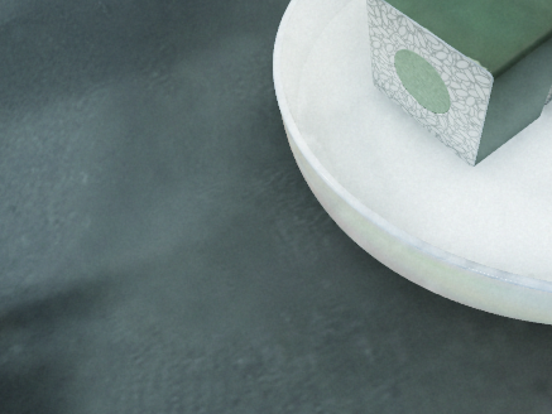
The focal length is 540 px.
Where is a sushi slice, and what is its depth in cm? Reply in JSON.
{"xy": [507, 56], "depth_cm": 10.4}
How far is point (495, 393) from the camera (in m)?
0.108
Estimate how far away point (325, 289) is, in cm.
12.9
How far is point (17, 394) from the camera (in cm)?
13.6
